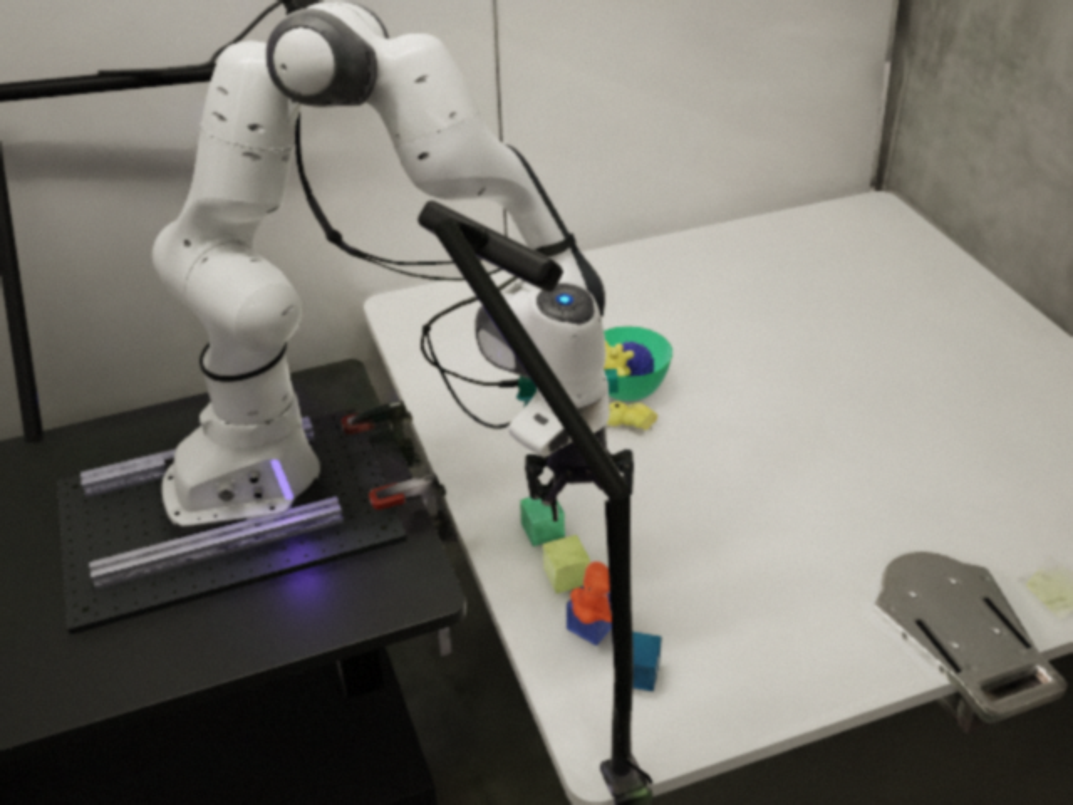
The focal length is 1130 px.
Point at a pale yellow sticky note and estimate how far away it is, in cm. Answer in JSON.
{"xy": [1052, 576], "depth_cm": 165.8}
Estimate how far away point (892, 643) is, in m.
1.573
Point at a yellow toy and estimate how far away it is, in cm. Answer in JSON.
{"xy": [641, 420], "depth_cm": 190.7}
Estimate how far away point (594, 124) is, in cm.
222.3
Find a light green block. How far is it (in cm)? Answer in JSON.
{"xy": [562, 576], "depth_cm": 163.8}
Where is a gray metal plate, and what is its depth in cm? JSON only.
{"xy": [922, 584], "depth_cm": 163.0}
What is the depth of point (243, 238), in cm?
144.9
